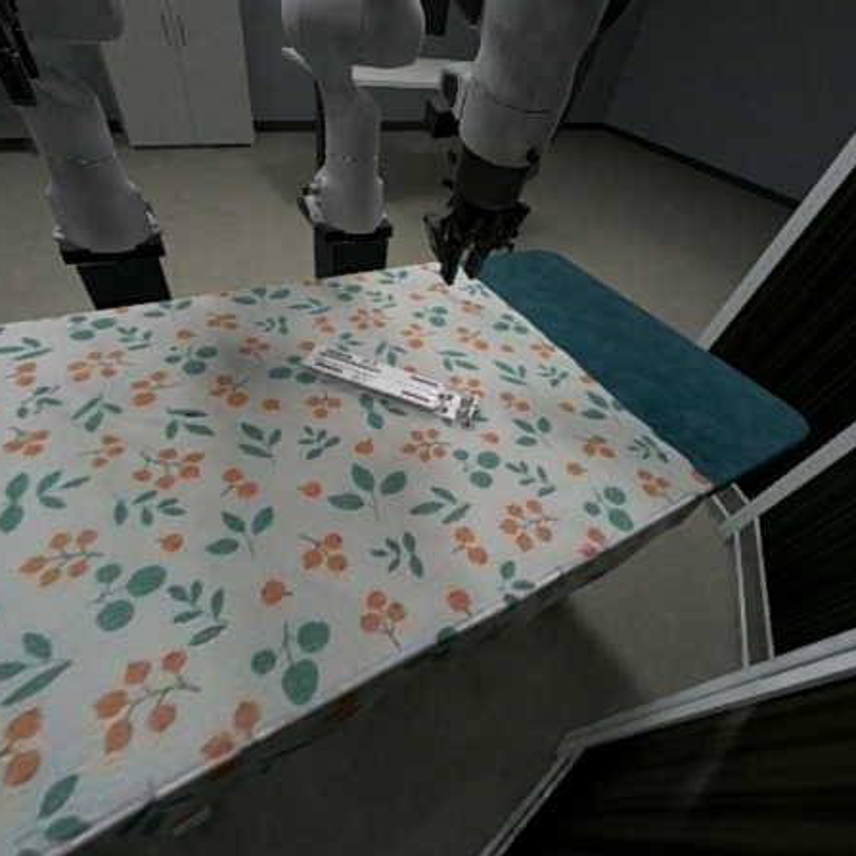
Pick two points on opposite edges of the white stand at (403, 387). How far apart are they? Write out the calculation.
True size ≈ 27.1 cm
Endpoints: (308, 356), (472, 410)
Apparent size = √((472 − 308)² + (410 − 356)²) = 173 px
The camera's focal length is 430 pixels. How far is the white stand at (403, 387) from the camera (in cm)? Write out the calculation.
Distance from the camera = focal length × true size / apparent size = 430 × 27.1 / 173 = 67.4 cm
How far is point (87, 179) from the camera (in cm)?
71.7
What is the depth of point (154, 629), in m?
0.408
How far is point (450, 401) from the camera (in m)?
0.673
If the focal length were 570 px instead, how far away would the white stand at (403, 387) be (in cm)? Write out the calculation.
Distance from the camera = focal length × true size / apparent size = 570 × 27.1 / 173 = 89.3 cm
